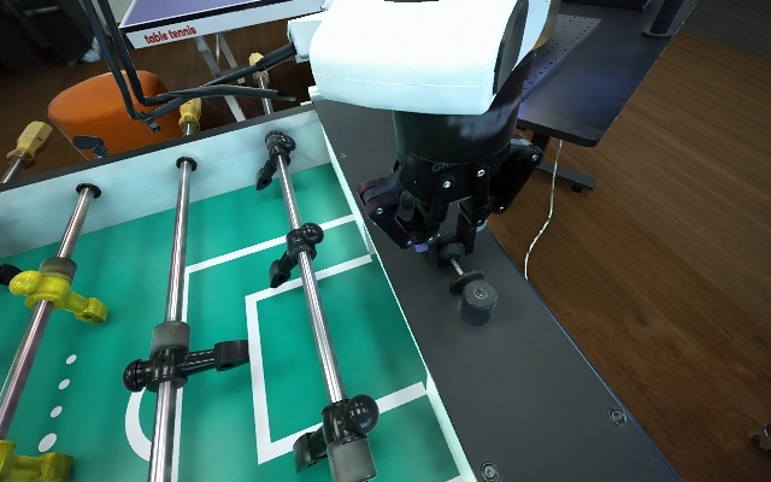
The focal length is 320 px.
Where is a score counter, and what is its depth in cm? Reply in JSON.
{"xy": [474, 313], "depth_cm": 25.0}
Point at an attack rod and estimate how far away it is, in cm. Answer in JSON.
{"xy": [56, 281], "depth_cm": 38.0}
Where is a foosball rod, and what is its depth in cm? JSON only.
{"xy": [348, 458], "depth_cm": 23.7}
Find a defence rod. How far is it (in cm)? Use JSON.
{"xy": [169, 377], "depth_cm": 29.2}
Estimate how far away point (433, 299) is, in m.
0.286
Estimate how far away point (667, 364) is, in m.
1.025
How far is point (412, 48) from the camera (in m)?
0.096
